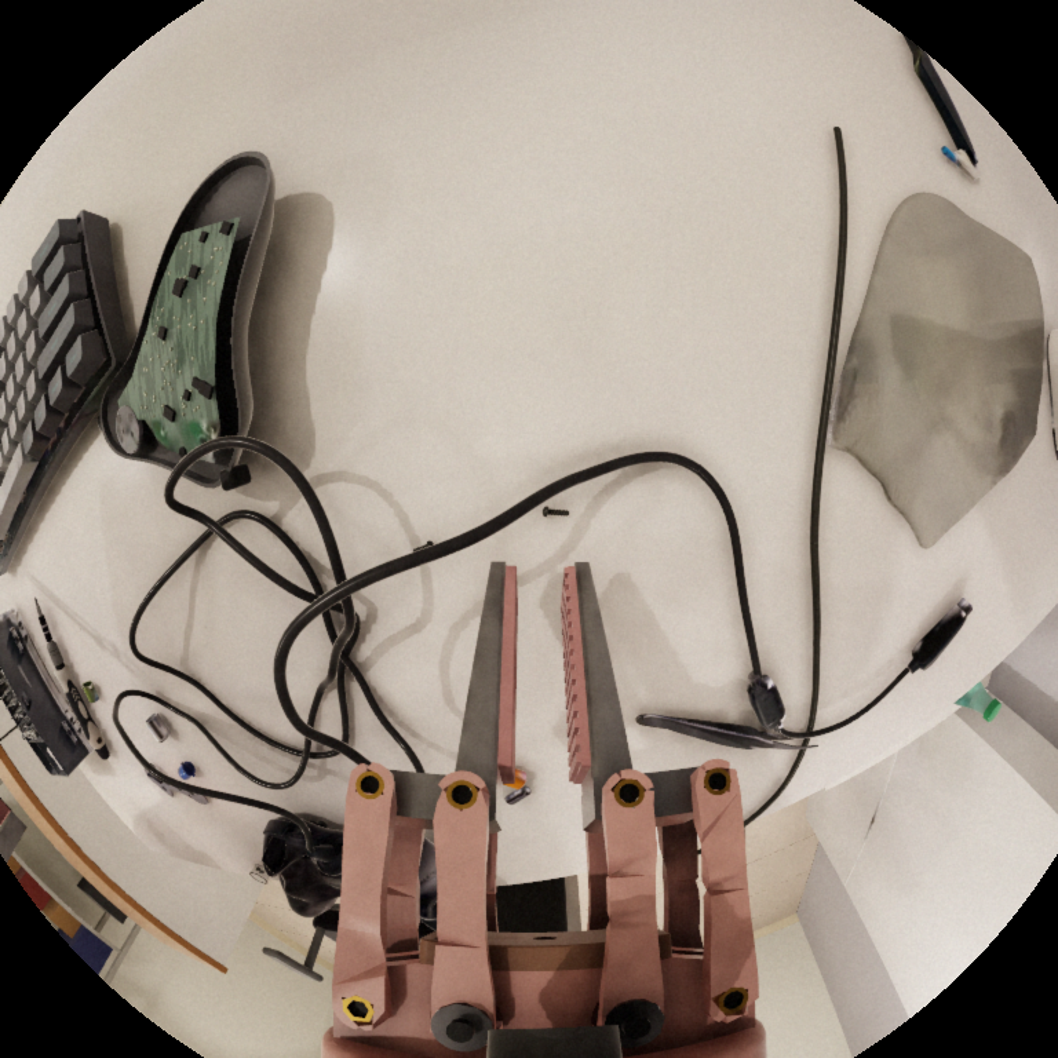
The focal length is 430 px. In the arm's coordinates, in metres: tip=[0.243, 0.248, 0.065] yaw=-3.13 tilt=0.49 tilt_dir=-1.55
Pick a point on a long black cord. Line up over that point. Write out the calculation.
Long black cord: pixel (816, 500)
Spot straight below the gripper: (538, 556)
Offset right in the image: about 0.111 m
Offset up in the image: about 0.023 m
Image right, in the arm's axes = (cos(yaw), sin(yaw)) = (cos(-3.13), sin(-3.13)) = (-1.000, -0.012)
Image up, in the arm's axes = (-sin(yaw), cos(yaw)) = (0.012, -1.000)
Move = offset right * image right + offset up * image up = 0.111 * (-1.000, -0.012) + 0.023 * (0.012, -1.000) = (-0.111, -0.024) m
Goal = tip + move = (0.243, 0.248) + (-0.111, -0.024) = (0.132, 0.224) m
Length of the move = sqrt((-0.111)^2 + (-0.024)^2) = 0.114 m
Lined up already (within 0.02 m)? 0.114 >= 0.02, so no
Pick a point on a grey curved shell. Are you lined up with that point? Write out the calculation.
Grey curved shell: pixel (936, 385)
Spot straight below the gripper: (538, 556)
Offset right in the image: about 0.188 m
Offset up in the image: about 0.082 m
Image right, in the arm's axes = (cos(yaw), sin(yaw)) = (cos(-3.13), sin(-3.13)) = (-1.000, -0.012)
Image up, in the arm's axes = (-sin(yaw), cos(yaw)) = (0.012, -1.000)
Move = offset right * image right + offset up * image up = 0.188 * (-1.000, -0.012) + 0.082 * (0.012, -1.000) = (-0.187, -0.084) m
Goal = tip + move = (0.243, 0.248) + (-0.187, -0.084) = (0.056, 0.164) m
Length of the move = sqrt((-0.187)^2 + (-0.084)^2) = 0.205 m
Lined up (within 0.02 m)? 0.205 >= 0.02, so no
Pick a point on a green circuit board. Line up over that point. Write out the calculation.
Green circuit board: pixel (216, 288)
Spot straight below the gripper: (538, 556)
Offset right in the image: about -0.108 m
Offset up in the image: about 0.103 m
Image right, in the arm's axes = (cos(yaw), sin(yaw)) = (cos(-3.13), sin(-3.13)) = (-1.000, -0.012)
Image up, in the arm's axes = (-sin(yaw), cos(yaw)) = (0.012, -1.000)
Move = offset right * image right + offset up * image up = -0.108 * (-1.000, -0.012) + 0.103 * (0.012, -1.000) = (0.109, -0.102) m
Goal = tip + move = (0.243, 0.248) + (0.109, -0.102) = (0.352, 0.146) m
Length of the move = sqrt(0.109^2 + (-0.102)^2) = 0.149 m
Lined up already (within 0.02 m)? 0.149 >= 0.02, so no
